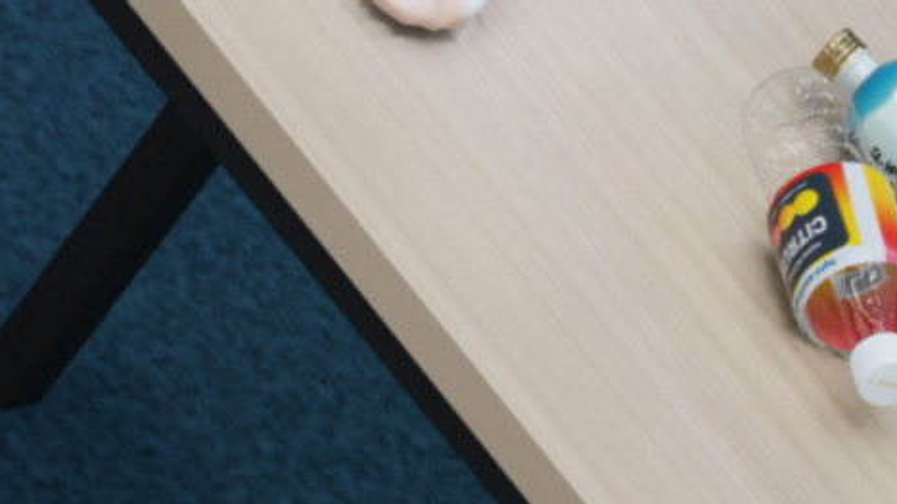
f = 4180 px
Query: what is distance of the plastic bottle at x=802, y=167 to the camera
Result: 2.12 meters.
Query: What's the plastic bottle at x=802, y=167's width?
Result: 0.07 meters.
